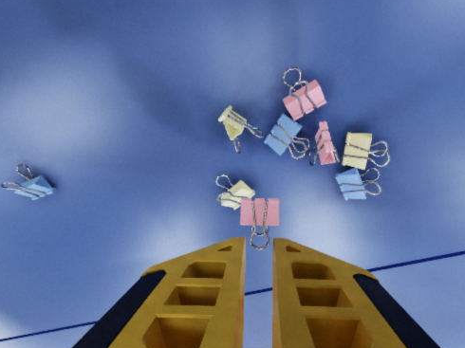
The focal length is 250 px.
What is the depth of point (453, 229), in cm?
12.8
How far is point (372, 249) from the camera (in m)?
0.138
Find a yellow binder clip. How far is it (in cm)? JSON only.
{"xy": [362, 151], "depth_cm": 10.3}
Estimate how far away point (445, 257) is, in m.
0.138
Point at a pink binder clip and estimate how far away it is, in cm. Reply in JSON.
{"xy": [259, 211], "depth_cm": 9.2}
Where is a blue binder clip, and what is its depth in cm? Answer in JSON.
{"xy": [283, 137], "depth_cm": 10.3}
